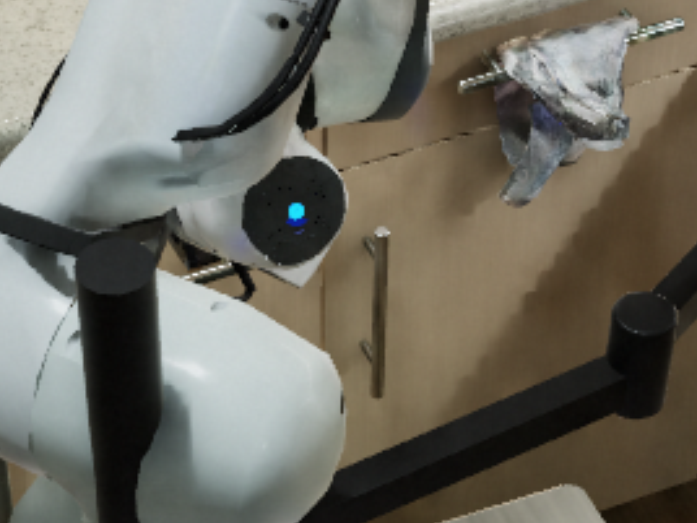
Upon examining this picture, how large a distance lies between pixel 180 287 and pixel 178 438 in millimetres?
82

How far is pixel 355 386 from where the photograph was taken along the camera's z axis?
7.190 feet

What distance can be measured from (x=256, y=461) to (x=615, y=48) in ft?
3.230

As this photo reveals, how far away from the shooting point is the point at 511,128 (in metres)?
2.034

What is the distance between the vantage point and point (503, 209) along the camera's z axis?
2117 mm

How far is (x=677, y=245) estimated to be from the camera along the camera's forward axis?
2.255m

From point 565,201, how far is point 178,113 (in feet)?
3.616

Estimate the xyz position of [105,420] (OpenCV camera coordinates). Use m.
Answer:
(-0.107, 0.070, 1.058)

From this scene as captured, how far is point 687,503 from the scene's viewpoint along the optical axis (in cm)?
265.8

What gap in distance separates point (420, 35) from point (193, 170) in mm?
477

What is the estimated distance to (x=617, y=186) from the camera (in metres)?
2.162

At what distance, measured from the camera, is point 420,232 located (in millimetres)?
2091

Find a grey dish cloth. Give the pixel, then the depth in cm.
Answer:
[576,89], 195.9 cm

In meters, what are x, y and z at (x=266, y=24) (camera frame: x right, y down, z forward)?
(-0.037, -0.106, 1.082)

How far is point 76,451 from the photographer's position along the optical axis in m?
1.094
